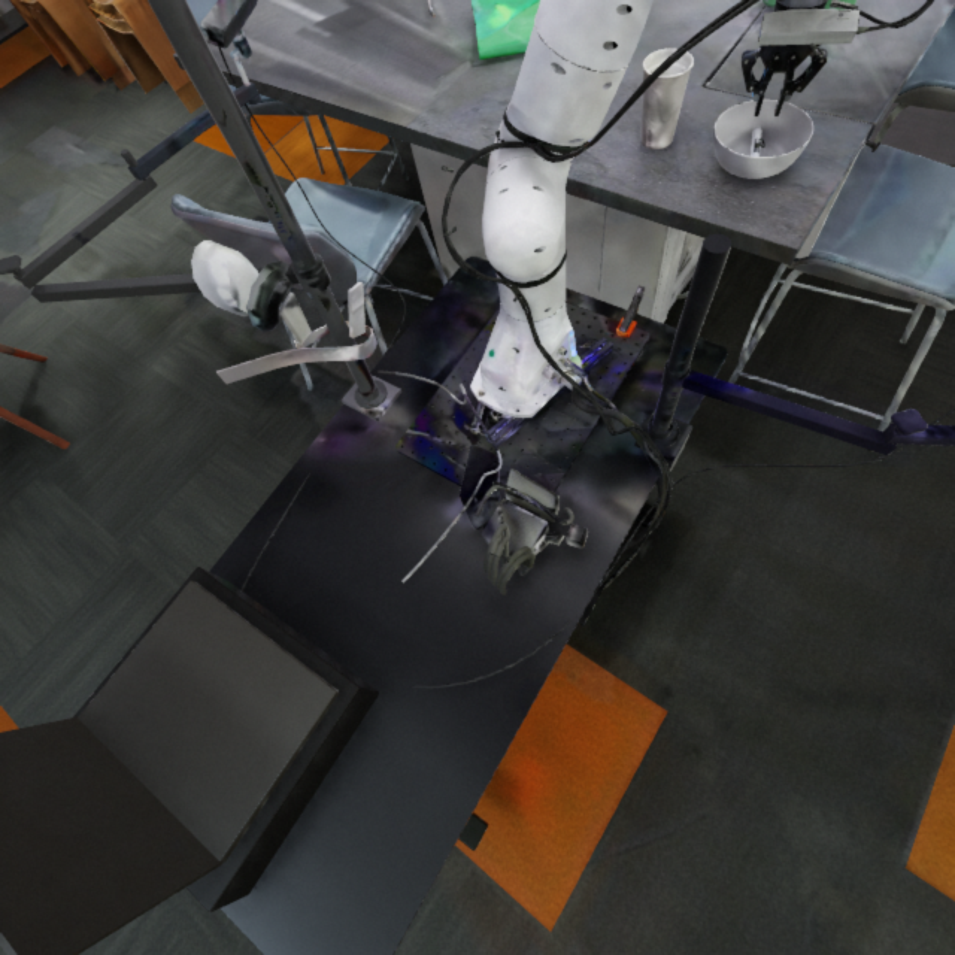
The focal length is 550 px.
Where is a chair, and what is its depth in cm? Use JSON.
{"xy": [863, 242], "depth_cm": 140.9}
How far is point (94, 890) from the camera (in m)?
0.567
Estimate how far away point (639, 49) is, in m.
1.297
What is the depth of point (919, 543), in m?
1.644
